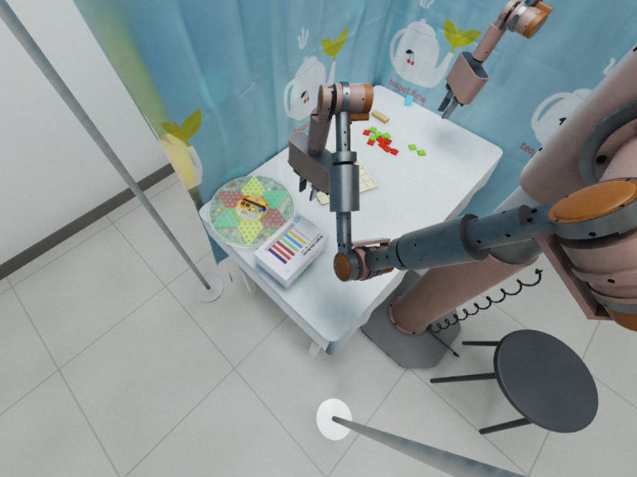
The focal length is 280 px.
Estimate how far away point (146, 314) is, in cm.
151.0
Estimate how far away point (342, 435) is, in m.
1.247
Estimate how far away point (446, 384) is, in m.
1.359
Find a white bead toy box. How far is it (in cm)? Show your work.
Location: (292, 260)
Opposite edges: (268, 272), (313, 224)
Span in the image = √((313 - 268)² + (272 - 224)²) = 66 px
True span ≈ 19.5 cm
Depth = focal length × true span / span in the image = 280 × 19.5 / 66 = 82.7 cm
